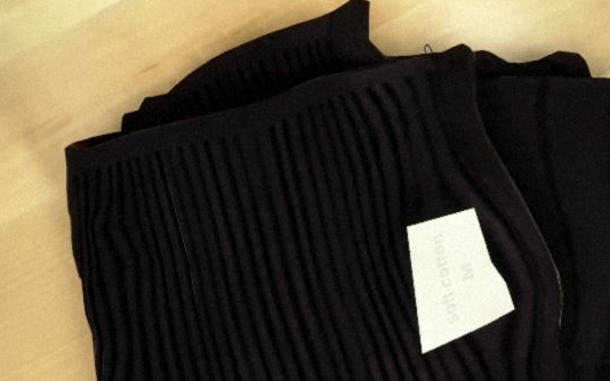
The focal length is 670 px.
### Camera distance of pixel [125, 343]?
About 23.8 centimeters.

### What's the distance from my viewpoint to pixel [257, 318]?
I'd say 22.5 centimeters.

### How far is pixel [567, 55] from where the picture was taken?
Its depth is about 23.1 centimeters.

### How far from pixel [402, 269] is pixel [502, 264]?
It's about 3.4 centimeters.

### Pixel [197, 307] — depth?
Its depth is about 23.3 centimeters.

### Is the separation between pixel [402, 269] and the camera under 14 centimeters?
No

